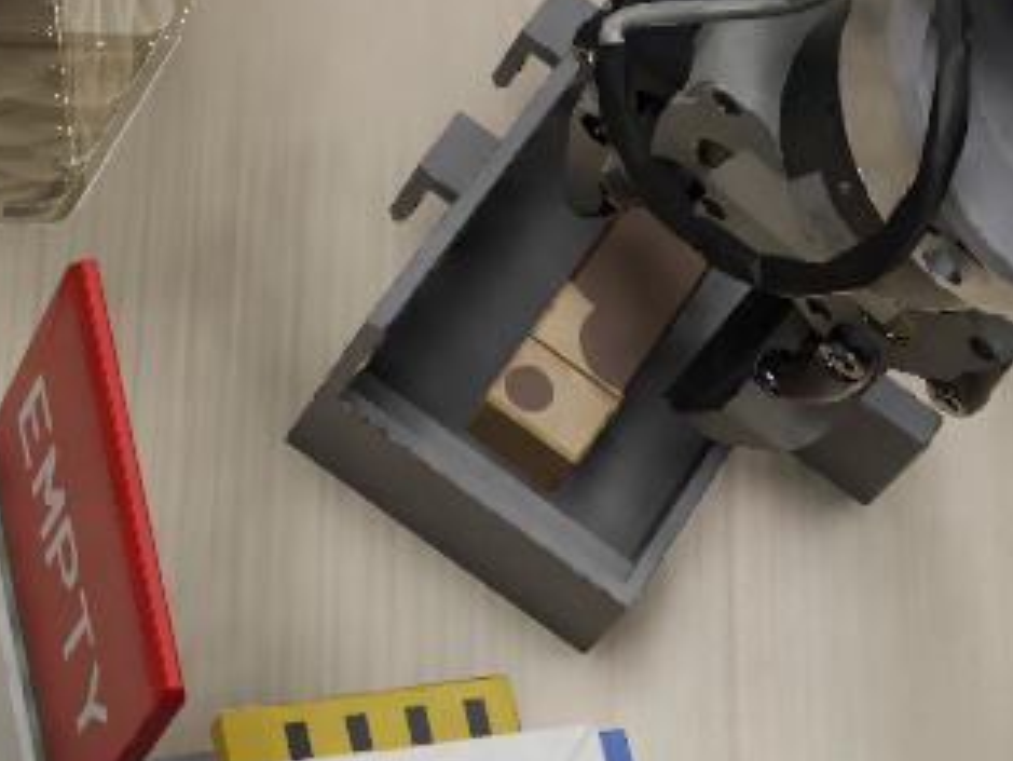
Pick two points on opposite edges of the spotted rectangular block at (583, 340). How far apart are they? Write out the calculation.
True span ≈ 2.2 cm
Edge pixels: (544, 312), (636, 378)
Span in the image = √((636 − 544)² + (378 − 312)²) = 113 px
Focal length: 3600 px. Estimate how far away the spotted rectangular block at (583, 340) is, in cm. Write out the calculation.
Depth = focal length × true span / span in the image = 3600 × 2.2 / 113 = 70.1 cm
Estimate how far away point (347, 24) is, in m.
0.74
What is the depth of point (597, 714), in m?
0.69
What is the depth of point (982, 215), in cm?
51.6
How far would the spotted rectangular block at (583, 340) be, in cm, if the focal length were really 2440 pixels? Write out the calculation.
Depth = focal length × true span / span in the image = 2440 × 2.2 / 113 = 47.5 cm
